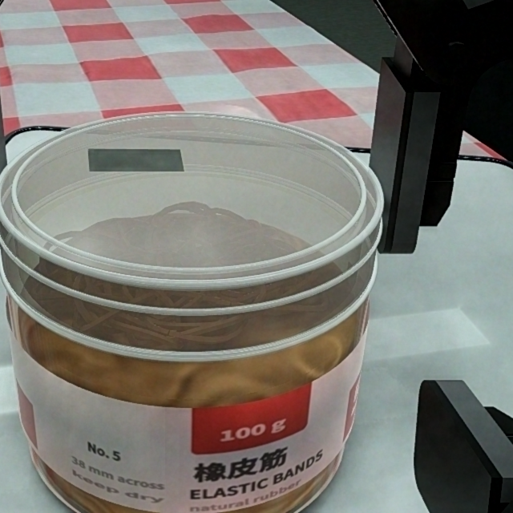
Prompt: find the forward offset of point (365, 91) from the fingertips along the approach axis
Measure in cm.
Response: around 30.6cm

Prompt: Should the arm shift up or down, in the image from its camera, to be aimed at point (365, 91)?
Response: up

